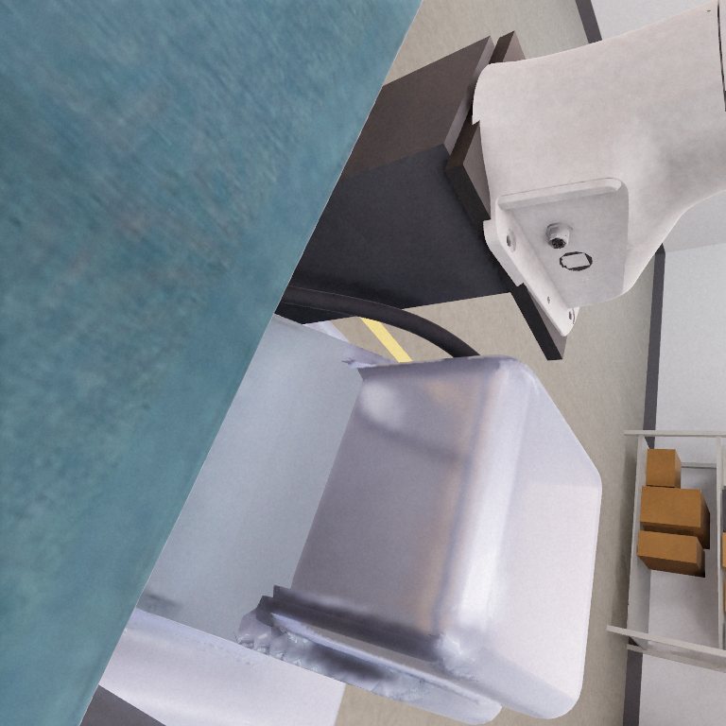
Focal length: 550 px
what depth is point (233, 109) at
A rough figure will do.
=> 22cm
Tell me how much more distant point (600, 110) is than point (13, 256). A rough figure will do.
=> 18cm
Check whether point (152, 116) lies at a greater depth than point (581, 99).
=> No
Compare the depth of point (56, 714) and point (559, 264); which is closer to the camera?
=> Point (56, 714)
